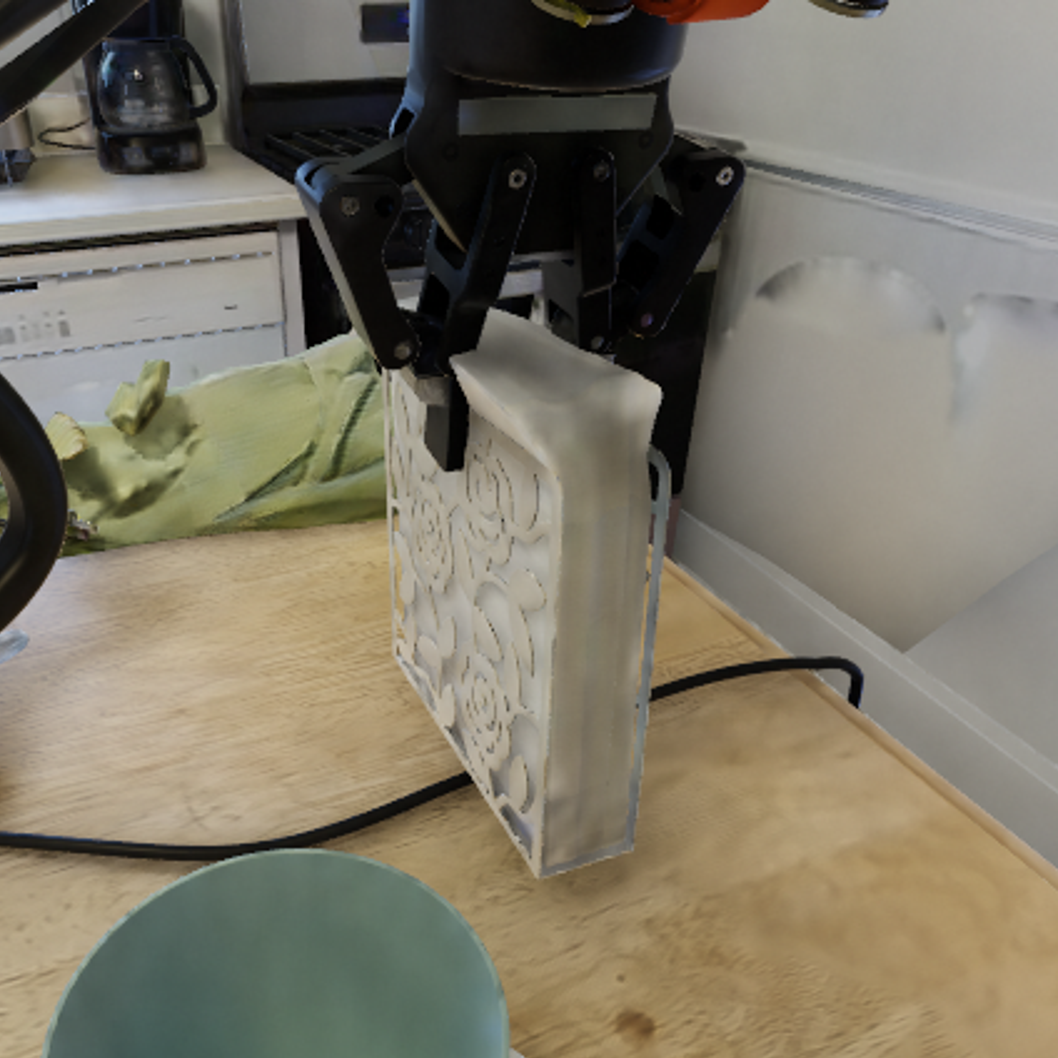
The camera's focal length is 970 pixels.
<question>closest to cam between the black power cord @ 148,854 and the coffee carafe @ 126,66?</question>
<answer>the black power cord</answer>
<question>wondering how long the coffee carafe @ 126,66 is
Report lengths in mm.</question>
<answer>197 mm</answer>
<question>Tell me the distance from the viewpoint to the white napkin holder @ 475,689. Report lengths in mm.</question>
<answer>368 mm</answer>
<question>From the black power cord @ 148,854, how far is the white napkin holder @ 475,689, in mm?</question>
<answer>144 mm</answer>
